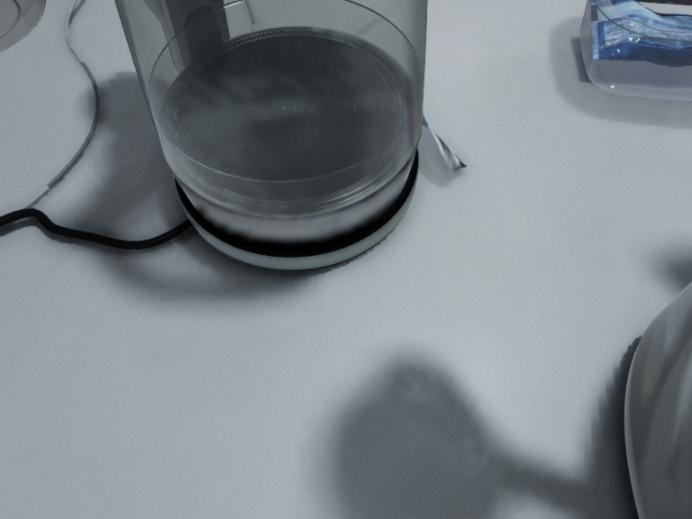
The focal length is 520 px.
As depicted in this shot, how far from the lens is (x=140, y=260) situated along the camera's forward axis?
0.32 m

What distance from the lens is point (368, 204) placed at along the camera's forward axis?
0.28m

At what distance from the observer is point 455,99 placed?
0.38 m

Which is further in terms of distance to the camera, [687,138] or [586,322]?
[687,138]

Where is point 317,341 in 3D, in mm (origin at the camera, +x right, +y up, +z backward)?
(-16, -45, -288)

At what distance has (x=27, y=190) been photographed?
1.121 ft

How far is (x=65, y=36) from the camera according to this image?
1.364ft

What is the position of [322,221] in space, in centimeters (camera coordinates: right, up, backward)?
(-1.3, 2.0, -27.2)

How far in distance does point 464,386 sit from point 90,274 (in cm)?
22.7

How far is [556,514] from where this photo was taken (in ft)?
0.80

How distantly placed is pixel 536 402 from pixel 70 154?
336mm

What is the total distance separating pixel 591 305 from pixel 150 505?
0.845 ft

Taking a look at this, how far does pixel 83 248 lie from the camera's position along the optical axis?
0.32 m

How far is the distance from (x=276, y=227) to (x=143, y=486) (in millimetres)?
143

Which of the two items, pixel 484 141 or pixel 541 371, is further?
pixel 484 141

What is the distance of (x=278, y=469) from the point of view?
10.03 inches

